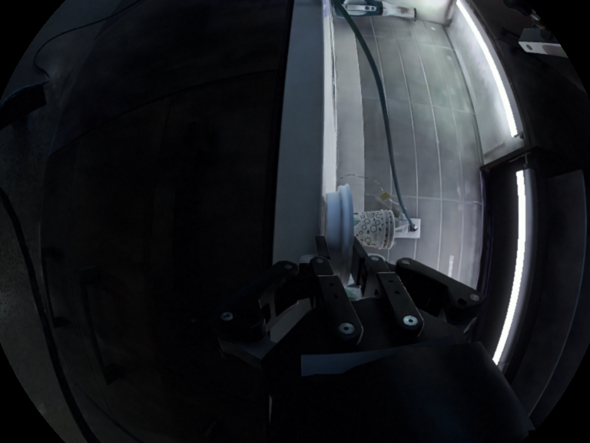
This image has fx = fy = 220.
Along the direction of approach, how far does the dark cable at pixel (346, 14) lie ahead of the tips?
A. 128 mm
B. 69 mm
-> A
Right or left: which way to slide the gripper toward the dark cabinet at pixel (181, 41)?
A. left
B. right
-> A
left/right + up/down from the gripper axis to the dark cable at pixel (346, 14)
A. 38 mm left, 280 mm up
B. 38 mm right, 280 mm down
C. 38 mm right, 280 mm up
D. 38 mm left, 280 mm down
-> C
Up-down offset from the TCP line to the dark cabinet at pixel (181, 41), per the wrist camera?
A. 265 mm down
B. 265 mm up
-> B
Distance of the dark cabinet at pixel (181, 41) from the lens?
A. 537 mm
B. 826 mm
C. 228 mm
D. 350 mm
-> C
